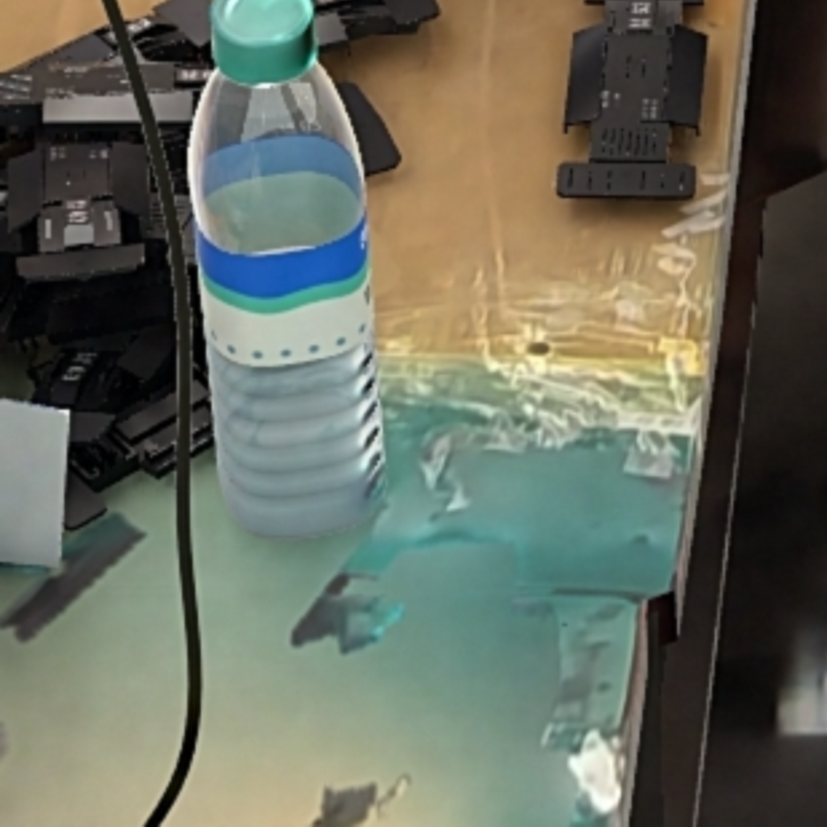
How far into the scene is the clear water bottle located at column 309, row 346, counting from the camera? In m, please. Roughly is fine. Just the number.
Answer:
2.7
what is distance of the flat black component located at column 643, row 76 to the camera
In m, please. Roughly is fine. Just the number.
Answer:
2.9
